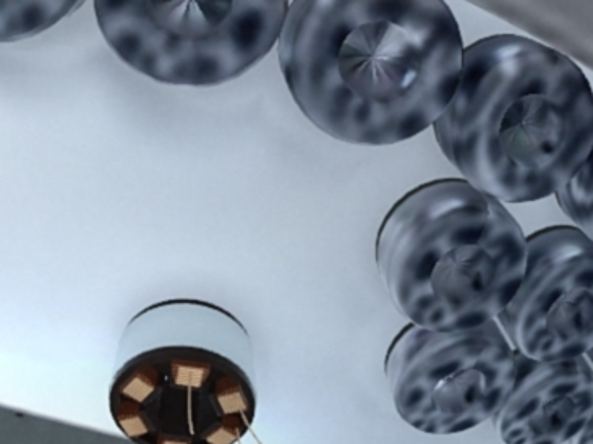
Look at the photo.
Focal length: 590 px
Distance of the wound stator @ 182,333 from camera < 29 cm? -> Yes
Distance of the spot at 208,414 from camera < 6 cm? -> No
Distance of the spot at 579,435 from camera < 30 cm? -> Yes
Distance of the spot at 227,426 from camera < 6 cm? -> No
Distance of the spot at 488,115 from camera < 4.8 cm? -> No
